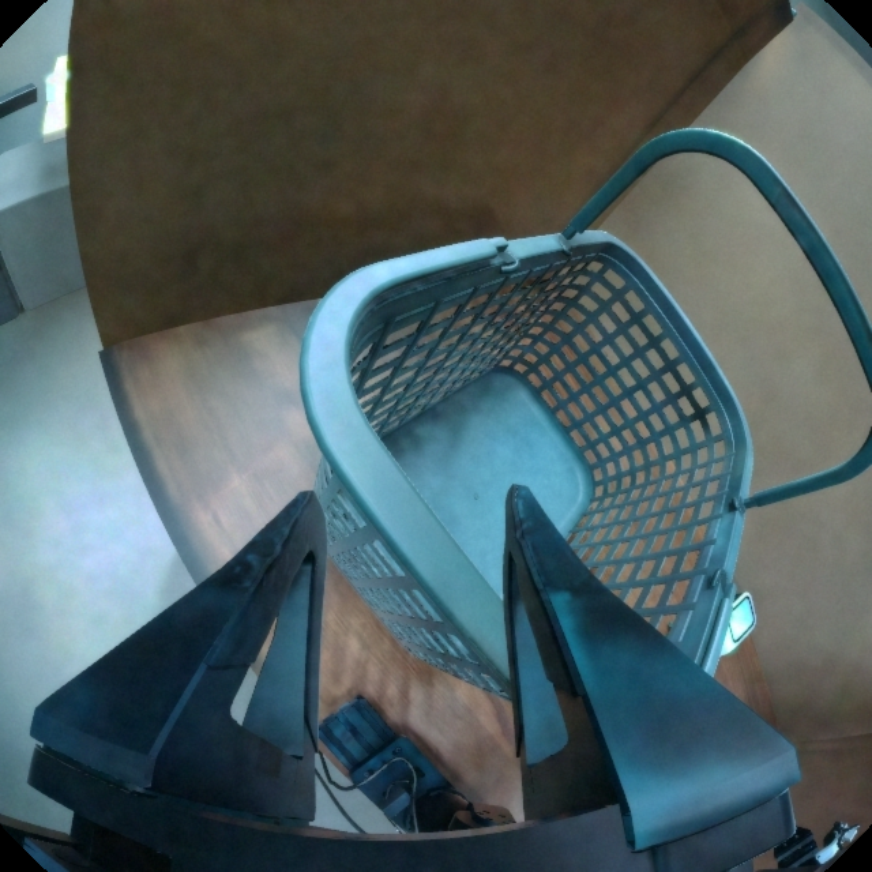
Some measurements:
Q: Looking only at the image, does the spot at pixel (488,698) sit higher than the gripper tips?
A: no
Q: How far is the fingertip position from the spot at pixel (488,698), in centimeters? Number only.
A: 40.7
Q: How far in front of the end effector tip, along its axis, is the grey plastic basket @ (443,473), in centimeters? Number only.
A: 26.3
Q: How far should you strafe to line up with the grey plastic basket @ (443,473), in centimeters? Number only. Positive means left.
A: -1.5
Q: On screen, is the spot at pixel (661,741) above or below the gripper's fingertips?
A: below
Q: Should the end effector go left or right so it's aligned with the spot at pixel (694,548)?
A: right
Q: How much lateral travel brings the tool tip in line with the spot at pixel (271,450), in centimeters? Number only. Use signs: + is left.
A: 16.2
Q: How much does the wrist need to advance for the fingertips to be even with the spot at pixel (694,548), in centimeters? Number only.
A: 10.0
